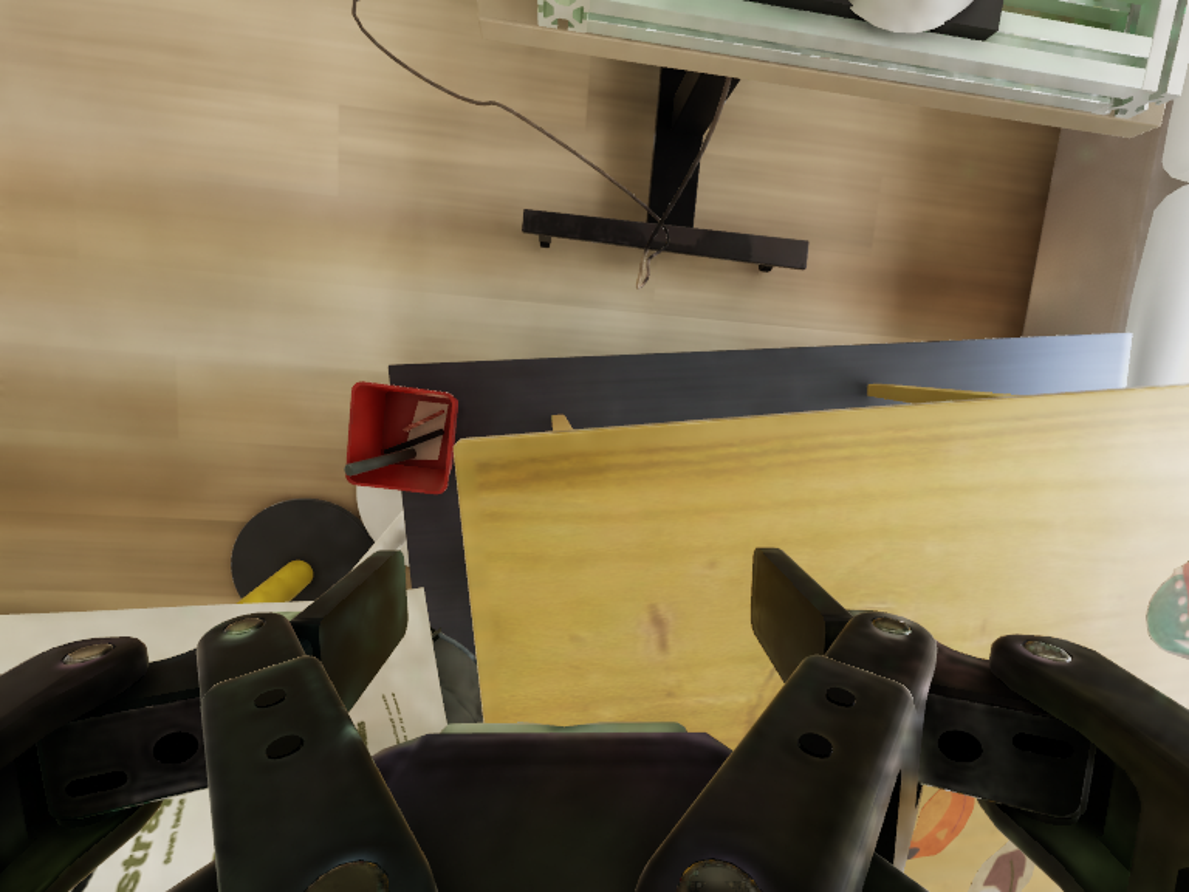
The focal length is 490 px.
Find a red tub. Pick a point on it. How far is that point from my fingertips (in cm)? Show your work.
Where the fingertips would meet: at (579, 566), depth ≈ 13.4 cm
Red tub: at (367, 411), depth ≈ 66.6 cm
Ahead = object depth − fingertip depth = 66.6 − 13.4 = 53.2 cm
Right of the fingertips ≈ -30.4 cm
Down from the fingertips ≈ -8.0 cm
Total distance = √(ahead² + right² + down²) = √(53.2² + (-30.4)² + (-8.0)²) = 61.8 cm
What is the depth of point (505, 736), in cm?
5.6
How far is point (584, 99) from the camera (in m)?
1.070
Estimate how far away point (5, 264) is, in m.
1.008
